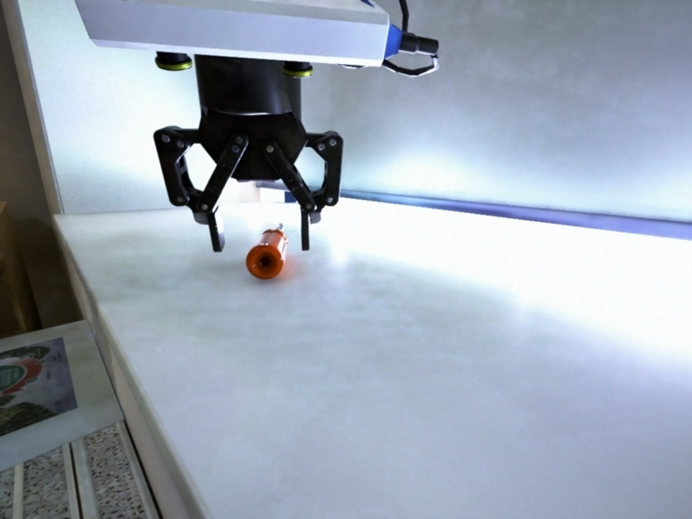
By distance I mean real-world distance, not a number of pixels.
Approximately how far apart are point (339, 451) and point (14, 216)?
1.496m

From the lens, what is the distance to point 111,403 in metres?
0.354

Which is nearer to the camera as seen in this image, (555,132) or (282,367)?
(282,367)

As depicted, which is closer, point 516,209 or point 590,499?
point 590,499

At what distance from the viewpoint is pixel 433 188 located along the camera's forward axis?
43.8 centimetres

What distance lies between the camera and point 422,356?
0.164m

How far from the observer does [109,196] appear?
23.40 inches

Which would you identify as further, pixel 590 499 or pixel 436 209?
pixel 436 209

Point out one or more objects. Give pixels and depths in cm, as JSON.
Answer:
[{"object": "orange screwdriver", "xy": [263, 266], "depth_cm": 26.2}]

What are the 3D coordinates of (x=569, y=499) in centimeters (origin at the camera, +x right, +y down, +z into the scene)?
(6.6, 7.1, 9.4)

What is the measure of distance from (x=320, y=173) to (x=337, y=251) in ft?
0.932

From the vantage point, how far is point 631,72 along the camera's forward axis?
0.921 feet

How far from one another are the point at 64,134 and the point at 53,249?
885 millimetres

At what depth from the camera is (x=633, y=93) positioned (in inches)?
11.10

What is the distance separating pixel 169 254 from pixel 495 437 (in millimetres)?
329

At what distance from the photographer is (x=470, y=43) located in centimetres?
37.2

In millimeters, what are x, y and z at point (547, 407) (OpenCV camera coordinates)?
(83, 61, 130)

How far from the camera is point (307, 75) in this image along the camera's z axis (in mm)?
172
